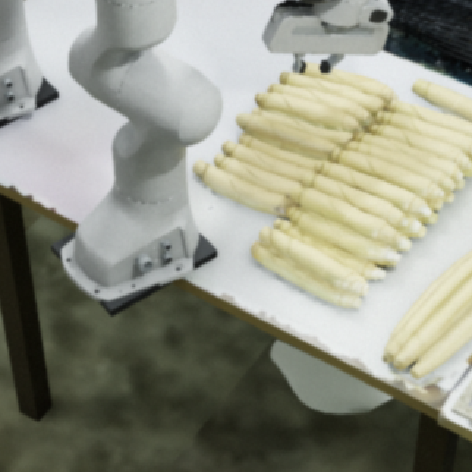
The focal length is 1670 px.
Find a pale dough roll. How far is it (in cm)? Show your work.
Position in the image: (345, 280)
Opposite edges: (262, 229), (361, 290)
Size in pixels = √((361 − 262)² + (290 − 229)²) = 116 px
Real size ≈ 18.7 cm
Distance from the camera = focal length × real size / size in pixels = 1670 × 18.7 / 116 = 269.2 cm
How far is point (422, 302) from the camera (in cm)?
249.9
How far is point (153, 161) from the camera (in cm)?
243.1
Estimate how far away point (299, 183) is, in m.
2.685
